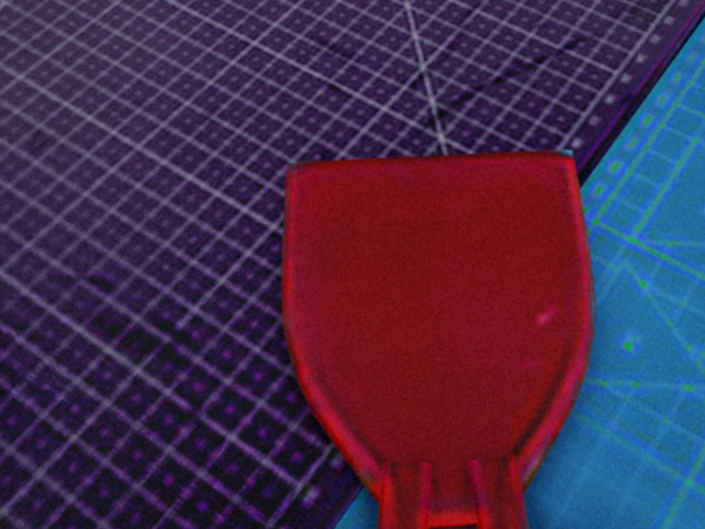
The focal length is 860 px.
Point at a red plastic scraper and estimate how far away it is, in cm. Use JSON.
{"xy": [412, 394], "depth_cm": 19.4}
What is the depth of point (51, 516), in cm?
18.5
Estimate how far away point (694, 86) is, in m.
0.25
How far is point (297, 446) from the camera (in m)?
0.19
